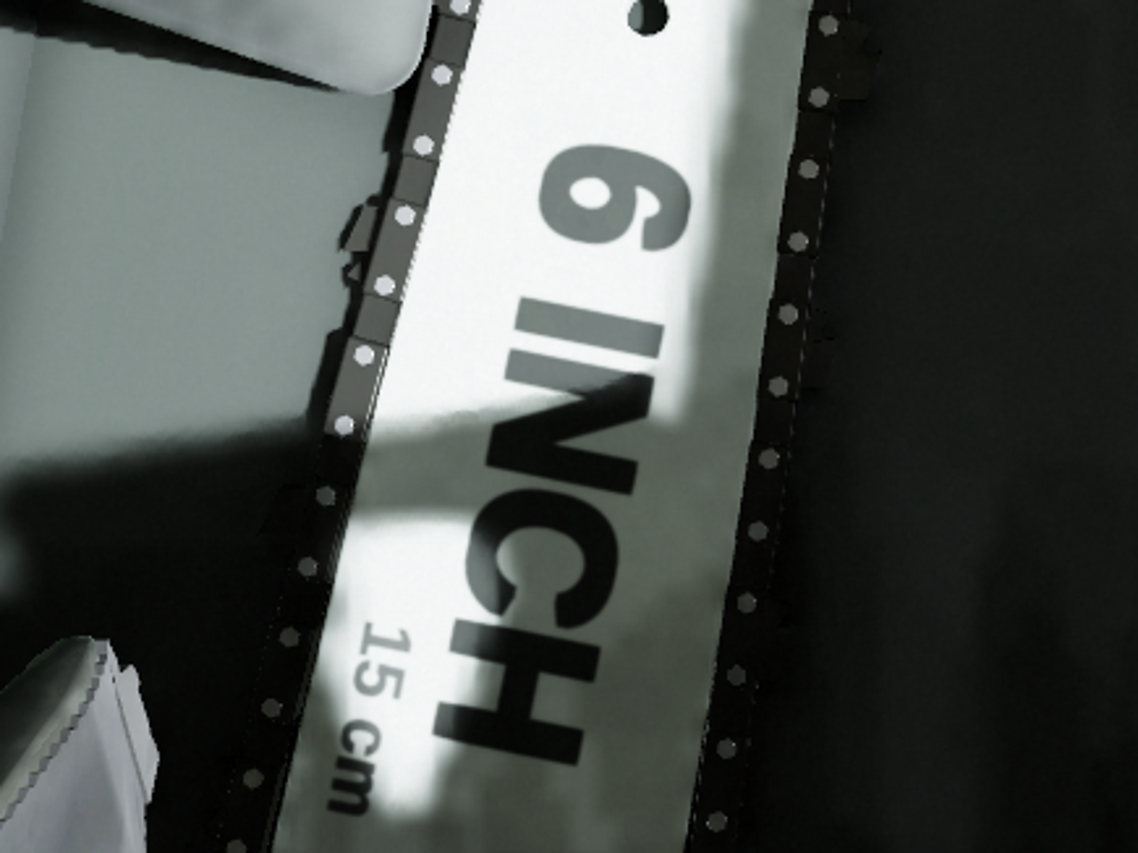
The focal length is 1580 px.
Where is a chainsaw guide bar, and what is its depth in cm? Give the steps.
Location: (558, 338)
Opposite edges: (405, 288), (761, 356)
Size in pixels = √((761 − 405)² + (356 − 288)²) = 362 px
True size ≈ 3.2 cm
Distance = focal length × true size / size in pixels = 1580 × 3.2 / 362 = 14.0 cm
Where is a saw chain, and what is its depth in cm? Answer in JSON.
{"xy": [302, 553], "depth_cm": 14.2}
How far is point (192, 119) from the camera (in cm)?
14.6
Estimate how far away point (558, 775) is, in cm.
14.1
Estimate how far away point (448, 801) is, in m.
0.141
